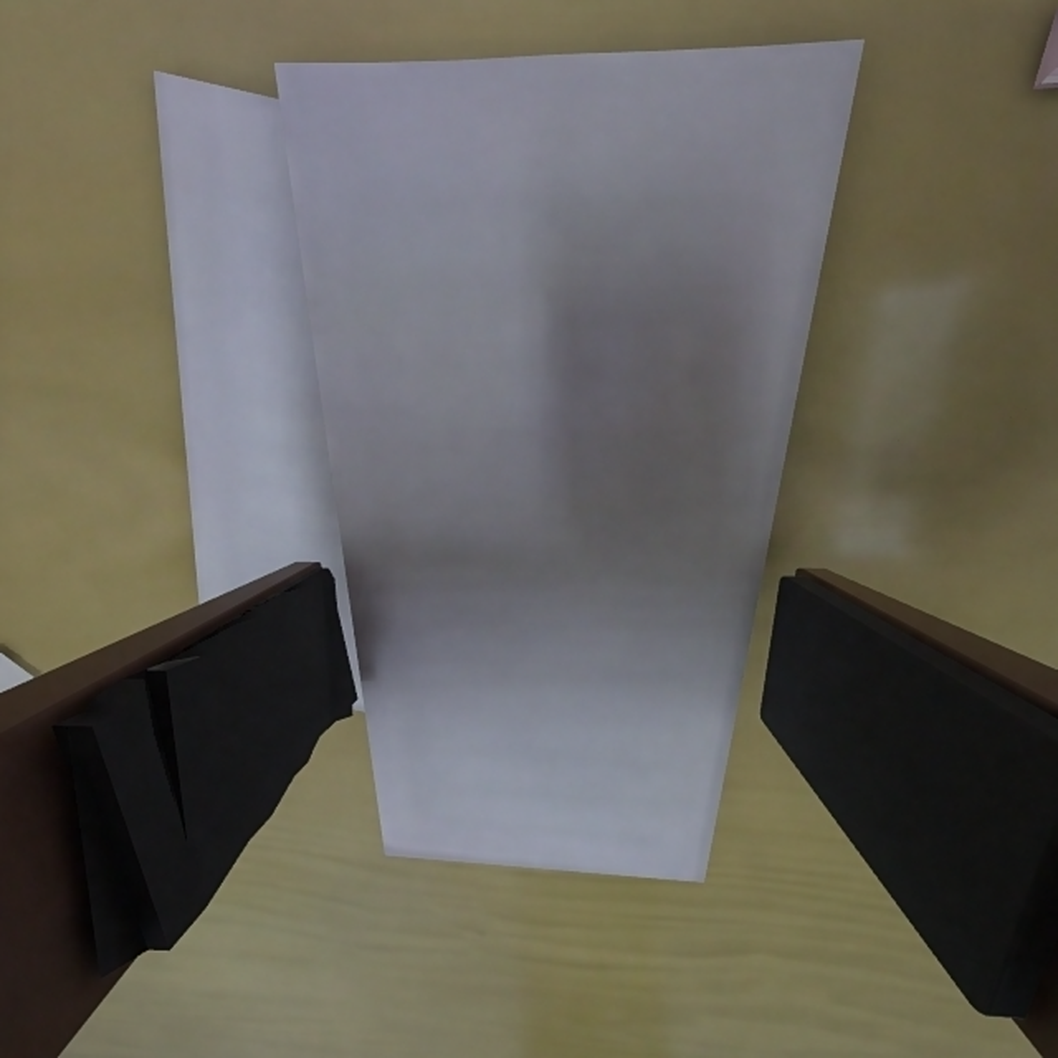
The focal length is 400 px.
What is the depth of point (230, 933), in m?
0.158
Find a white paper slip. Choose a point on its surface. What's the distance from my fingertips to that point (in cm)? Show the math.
Where the fingertips would meet: at (550, 644), depth: about 6.6 cm
White paper slip: at (566, 691), depth: about 7.3 cm
Ahead = object depth - fingertip depth = 7.3 - 6.6 = 0.7 cm
Right of the fingertips: about 0.3 cm
Down from the fingertips: about 1.1 cm
Straight-line distance = sqrt(ahead^2 + right^2 + down^2) = sqrt(0.7^2 + 0.3^2 + 1.1^2) = 1.3 cm
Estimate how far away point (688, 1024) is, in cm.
15.0
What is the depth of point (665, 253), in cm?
5.3
